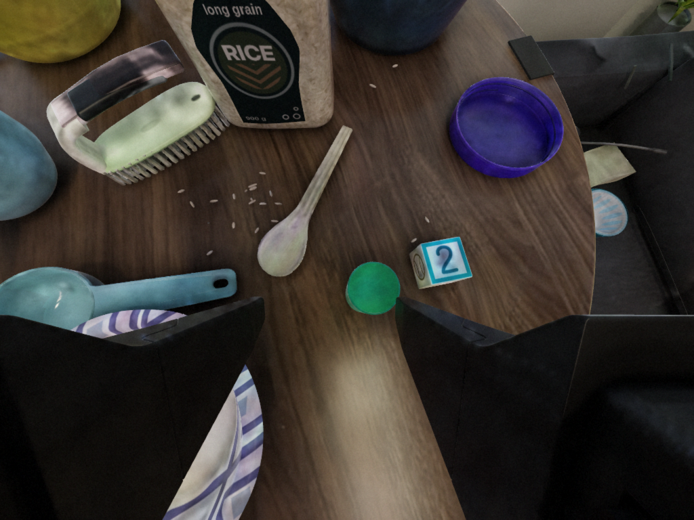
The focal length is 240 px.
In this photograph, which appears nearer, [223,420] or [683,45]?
[223,420]

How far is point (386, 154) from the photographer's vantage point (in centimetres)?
21.7

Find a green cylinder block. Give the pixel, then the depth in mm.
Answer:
(378, 290), 130 mm

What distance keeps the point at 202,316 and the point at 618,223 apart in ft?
3.983

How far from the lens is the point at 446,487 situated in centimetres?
16.2

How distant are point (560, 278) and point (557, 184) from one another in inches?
3.38

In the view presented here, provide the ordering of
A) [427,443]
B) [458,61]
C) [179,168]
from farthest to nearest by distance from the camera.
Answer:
[458,61] > [179,168] > [427,443]

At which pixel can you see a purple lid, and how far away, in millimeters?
(481, 135), 221 millimeters

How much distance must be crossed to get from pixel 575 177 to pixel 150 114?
0.367 m

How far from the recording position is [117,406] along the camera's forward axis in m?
0.043

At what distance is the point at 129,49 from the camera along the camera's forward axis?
0.784ft

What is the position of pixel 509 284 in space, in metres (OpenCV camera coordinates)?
(0.132, 0.020, 0.193)

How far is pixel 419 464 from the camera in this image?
0.165m

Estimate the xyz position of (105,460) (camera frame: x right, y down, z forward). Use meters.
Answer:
(-0.042, 0.035, 0.041)

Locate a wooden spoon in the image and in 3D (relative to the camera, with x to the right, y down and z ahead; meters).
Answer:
(291, 248), at (-0.045, -0.010, 0.195)

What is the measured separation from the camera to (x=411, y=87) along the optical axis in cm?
23.4

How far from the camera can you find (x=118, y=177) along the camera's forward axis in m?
0.192

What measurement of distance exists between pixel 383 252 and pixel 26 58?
1.217 feet

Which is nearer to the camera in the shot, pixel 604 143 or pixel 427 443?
pixel 427 443

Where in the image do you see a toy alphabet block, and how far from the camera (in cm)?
(442, 260), 16.5 cm

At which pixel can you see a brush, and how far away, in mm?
(129, 150), 187 mm

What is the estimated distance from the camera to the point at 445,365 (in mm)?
59
